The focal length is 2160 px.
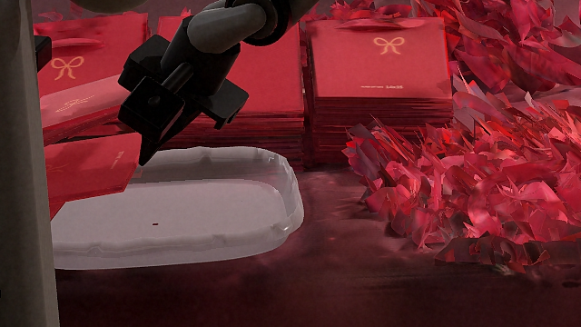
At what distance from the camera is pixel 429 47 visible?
2135 mm

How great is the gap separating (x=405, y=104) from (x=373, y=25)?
0.14m

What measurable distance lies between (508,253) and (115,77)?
0.41 m

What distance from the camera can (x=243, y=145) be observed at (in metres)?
2.07

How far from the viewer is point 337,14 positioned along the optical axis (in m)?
2.18

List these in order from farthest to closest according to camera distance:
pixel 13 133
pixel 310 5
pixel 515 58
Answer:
1. pixel 515 58
2. pixel 310 5
3. pixel 13 133

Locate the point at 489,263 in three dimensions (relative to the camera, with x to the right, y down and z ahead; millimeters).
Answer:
(173, 87, 1870)

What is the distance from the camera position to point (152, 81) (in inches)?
71.73

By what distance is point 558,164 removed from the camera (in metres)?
1.99

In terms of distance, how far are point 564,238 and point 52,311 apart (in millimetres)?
566

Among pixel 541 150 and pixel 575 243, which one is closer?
pixel 575 243

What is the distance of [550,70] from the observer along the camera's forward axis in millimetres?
2236

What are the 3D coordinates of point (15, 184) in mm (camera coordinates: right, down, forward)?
(-176, 14, 1386)

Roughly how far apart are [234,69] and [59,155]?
214 mm

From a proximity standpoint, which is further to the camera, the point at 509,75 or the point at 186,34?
the point at 509,75

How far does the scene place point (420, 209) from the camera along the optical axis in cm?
193.3

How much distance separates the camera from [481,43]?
2.22 meters
